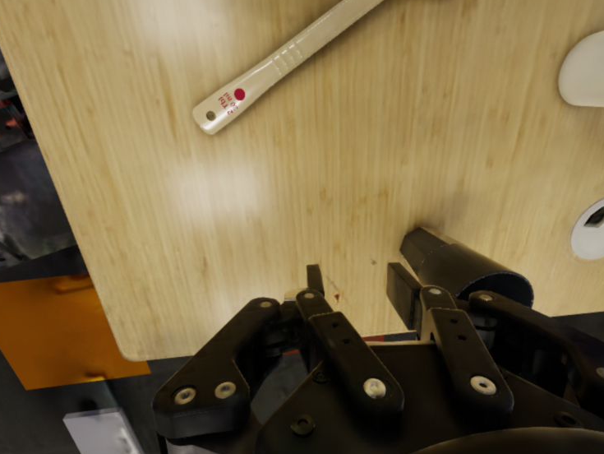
Measured from the camera, point (242,381) is eight centimetres away.
Point (29,362) sits deeper in the scene than the beige spoon seen at (222,108), by one hundred nine centimetres.
Of point (94,120) and point (362,334), the shallower in depth is point (94,120).
The distance between the lens and point (551,142) is thirty-two centimetres.
Along the camera's viewing axis, point (257,153) is thirty centimetres out.
